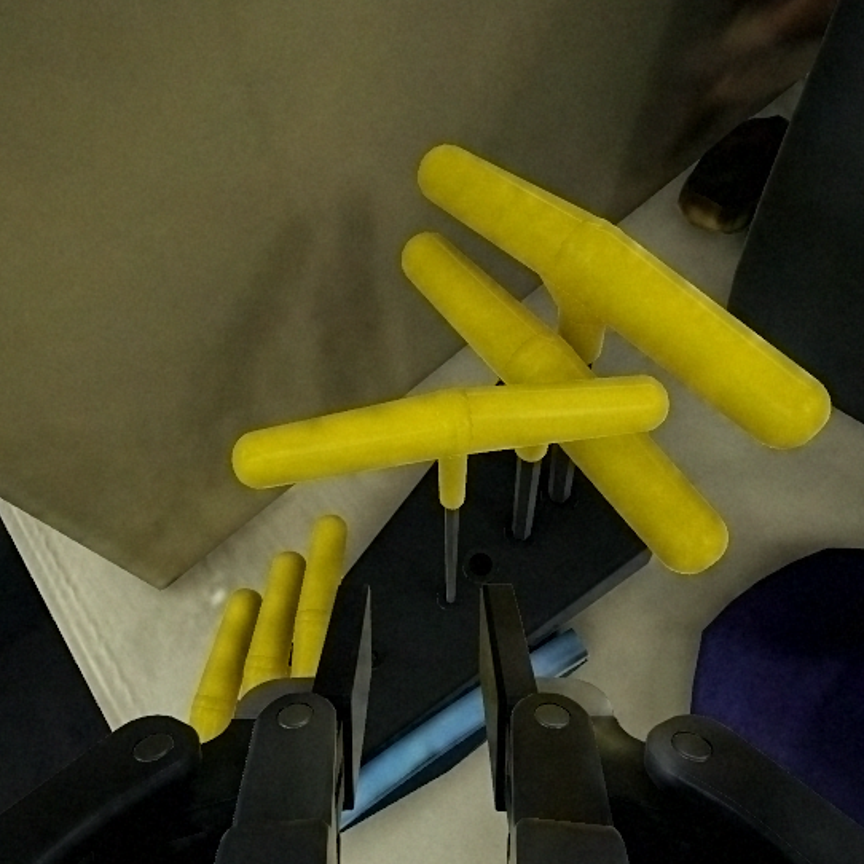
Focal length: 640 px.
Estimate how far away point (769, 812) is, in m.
0.077
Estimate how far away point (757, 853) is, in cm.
7.6
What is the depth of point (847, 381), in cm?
34.0
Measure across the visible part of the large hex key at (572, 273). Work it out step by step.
Actual span ≈ 12.6 cm
Endpoints: (422, 159), (798, 446)
Span in pixels = √((798 − 422)² + (446 − 159)²) = 473 px
